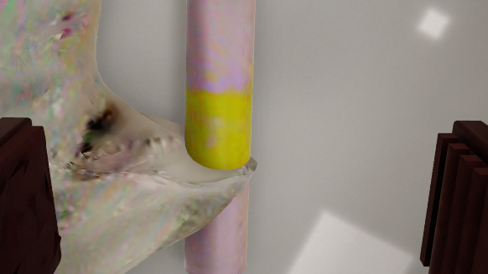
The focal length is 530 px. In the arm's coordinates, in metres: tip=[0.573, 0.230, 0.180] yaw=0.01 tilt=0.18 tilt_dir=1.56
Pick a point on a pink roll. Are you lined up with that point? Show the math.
Pink roll: at (213, 64)
Going straight down, the gripper lands at: (242, 92)
Error right in the image: about -0.013 m
Error up in the image: about 0.012 m
Image right, in the arm's axes = (cos(yaw), sin(yaw)) = (cos(0.01), sin(0.01)) = (1.000, 0.010)
Image up, in the arm's axes = (-sin(yaw), cos(yaw)) = (-0.010, 1.000)
Move = error right * image right + error up * image up = -0.013 * (1.000, 0.010) + 0.012 * (-0.010, 1.000) = (-0.013, 0.012) m
Target = tip + move = (0.573, 0.230) + (-0.013, 0.012) = (0.560, 0.242) m
Distance to move = sqrt((-0.013)^2 + 0.012^2) = 0.018 m
Lined up (within 0.02 m)? 0.018 < 0.02, so yes
